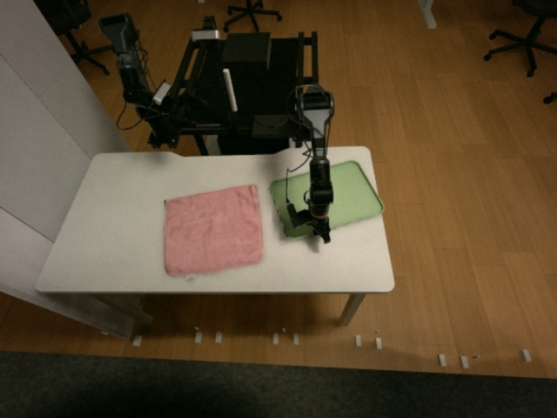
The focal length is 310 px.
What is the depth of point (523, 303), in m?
1.62
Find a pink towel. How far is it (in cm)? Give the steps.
Location: (193, 224)
Edge pixels: (164, 242), (261, 223)
Span in pixels = √((261 − 164)² + (242 − 223)²) = 99 px
Physical span ≈ 34.4 cm
Distance from the camera = focal length × physical span / span in pixels = 310 × 34.4 / 99 = 107.7 cm
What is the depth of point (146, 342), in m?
1.63
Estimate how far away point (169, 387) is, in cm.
150.8
